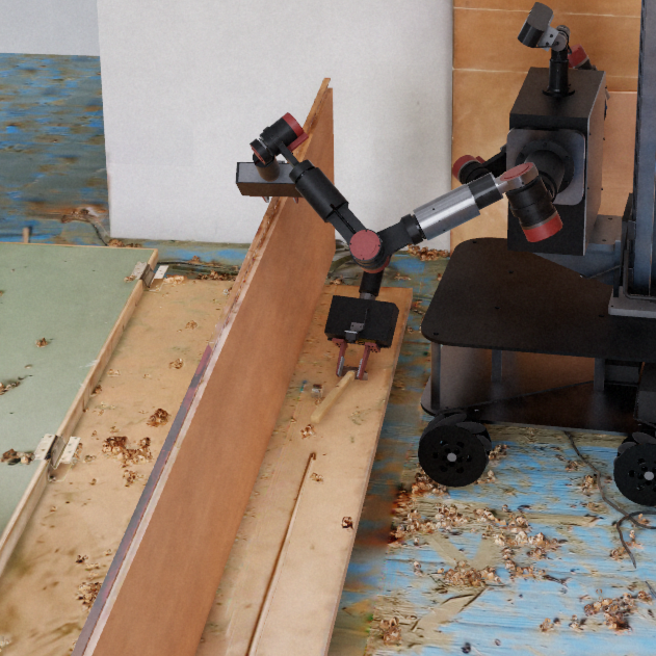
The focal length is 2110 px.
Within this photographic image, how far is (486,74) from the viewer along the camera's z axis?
205.13 inches

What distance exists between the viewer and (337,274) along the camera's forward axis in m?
5.343

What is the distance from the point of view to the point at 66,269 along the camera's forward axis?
4.968 metres

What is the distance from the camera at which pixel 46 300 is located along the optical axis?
4.812 m

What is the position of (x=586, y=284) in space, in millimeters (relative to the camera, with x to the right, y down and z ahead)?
(558, -94, 4553)

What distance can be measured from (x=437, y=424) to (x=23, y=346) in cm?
94.3

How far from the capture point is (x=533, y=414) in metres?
4.388

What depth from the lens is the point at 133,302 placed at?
15.850 ft

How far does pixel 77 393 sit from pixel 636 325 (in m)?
1.168

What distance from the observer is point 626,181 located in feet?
16.978

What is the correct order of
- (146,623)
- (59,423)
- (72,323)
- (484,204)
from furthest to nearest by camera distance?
(72,323)
(59,423)
(484,204)
(146,623)

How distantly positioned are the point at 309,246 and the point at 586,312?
65.3 cm

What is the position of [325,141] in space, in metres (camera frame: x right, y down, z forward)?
(-0.005, -0.428, 4.863)

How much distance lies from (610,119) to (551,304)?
83.8 centimetres

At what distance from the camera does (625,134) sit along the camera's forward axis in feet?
16.870

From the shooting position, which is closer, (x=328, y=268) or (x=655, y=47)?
(x=655, y=47)

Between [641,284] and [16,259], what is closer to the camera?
[641,284]

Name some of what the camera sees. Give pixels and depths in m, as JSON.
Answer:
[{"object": "wooden trim strip", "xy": [84, 637], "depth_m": 2.881}, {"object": "long cable", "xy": [599, 483], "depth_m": 4.359}]
